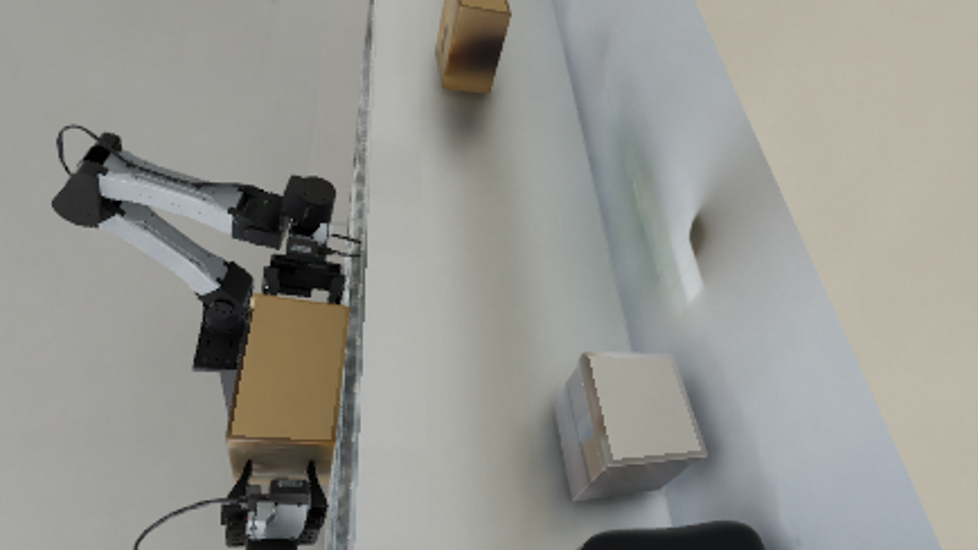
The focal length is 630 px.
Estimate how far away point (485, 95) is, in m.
1.12
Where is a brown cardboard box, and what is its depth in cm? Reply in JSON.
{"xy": [476, 23], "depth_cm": 101.1}
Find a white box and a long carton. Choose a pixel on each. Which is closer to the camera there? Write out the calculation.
White box: pixel (620, 418), depth: about 68.9 cm
Long carton: pixel (298, 404), depth: about 79.3 cm
Depths: 68.9 < 79.3
Closer to the camera: white box
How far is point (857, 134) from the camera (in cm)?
55.4
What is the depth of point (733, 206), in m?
0.72
